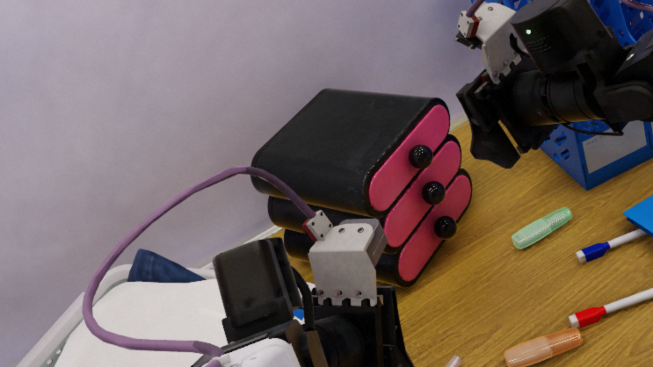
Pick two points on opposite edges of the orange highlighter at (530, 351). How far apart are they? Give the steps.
Physical size ~ 4.8 cm
Opposite edges: (506, 361), (548, 345)
Size in the image = sqrt((548 - 506)**2 + (361 - 345)**2) = 45 px
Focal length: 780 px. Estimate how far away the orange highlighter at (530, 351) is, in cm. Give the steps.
Depth = focal length * physical size / size in the image = 780 * 4.8 / 45 = 83.2 cm
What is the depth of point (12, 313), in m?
1.051
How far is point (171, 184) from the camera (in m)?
1.099
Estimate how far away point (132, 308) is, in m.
0.951
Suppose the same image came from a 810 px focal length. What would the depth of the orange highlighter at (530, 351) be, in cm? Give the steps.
Depth = focal length * physical size / size in the image = 810 * 4.8 / 45 = 86.4 cm
